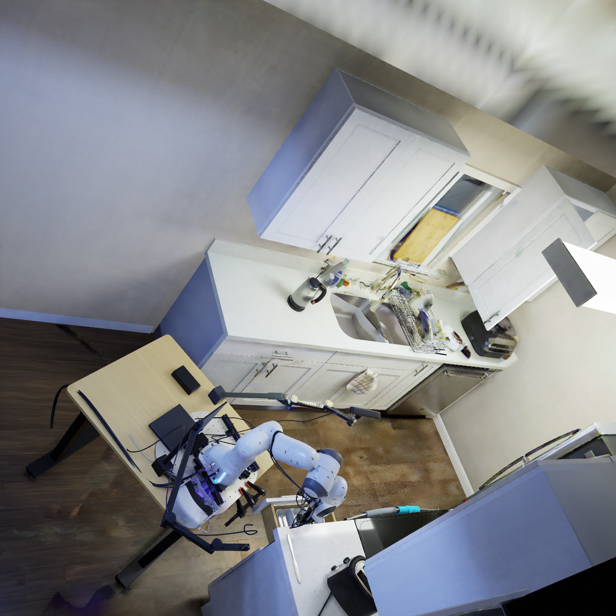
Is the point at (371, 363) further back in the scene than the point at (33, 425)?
yes

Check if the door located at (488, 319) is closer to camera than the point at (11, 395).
no

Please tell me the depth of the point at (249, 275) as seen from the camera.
3.93m

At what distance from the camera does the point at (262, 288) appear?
3.94m

